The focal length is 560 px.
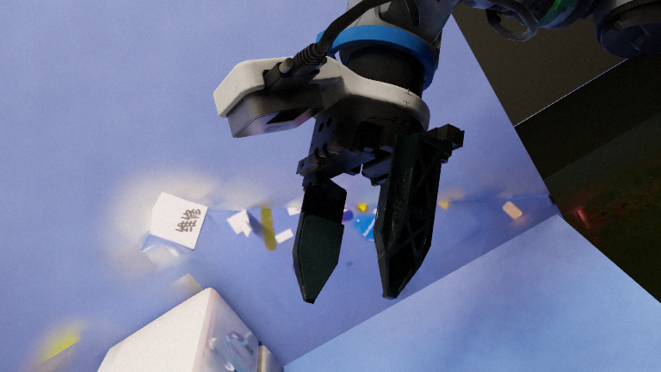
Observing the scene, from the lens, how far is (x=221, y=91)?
11.58 inches

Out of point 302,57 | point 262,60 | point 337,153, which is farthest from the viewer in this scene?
point 337,153

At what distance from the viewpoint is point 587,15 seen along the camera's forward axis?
14.16 inches

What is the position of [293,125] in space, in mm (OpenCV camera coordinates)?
(-21, -34, 316)

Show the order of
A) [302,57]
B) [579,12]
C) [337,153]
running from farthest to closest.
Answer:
[579,12]
[337,153]
[302,57]

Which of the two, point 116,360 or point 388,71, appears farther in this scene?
point 116,360

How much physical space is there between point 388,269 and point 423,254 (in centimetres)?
2.0

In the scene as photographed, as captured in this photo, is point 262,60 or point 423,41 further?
point 423,41

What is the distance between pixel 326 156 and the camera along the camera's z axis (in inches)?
12.43

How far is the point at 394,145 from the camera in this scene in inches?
10.62

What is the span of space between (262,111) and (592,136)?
199.1 cm

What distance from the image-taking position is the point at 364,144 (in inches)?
11.71

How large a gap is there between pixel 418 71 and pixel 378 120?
0.048 m

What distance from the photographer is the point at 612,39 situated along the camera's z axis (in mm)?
343

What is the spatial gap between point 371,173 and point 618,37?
0.565 feet

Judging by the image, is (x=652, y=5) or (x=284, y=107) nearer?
(x=284, y=107)

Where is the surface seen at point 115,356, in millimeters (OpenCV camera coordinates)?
(-210, 166, 547)

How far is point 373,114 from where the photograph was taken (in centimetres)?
29.9

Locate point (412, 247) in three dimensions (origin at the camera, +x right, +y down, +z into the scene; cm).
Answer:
(3.8, 2.8, 25.9)

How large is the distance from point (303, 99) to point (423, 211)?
84 mm

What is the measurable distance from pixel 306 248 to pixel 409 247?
0.092 meters

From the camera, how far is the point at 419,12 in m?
0.327

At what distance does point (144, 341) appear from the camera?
53.4 cm
